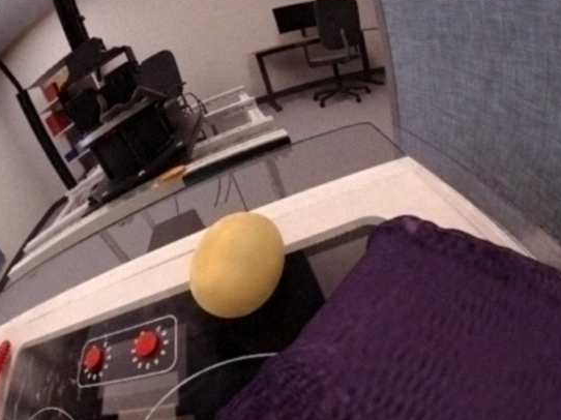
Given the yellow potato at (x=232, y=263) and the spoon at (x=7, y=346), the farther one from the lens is the spoon.
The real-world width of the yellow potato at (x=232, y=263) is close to 0.033 m.
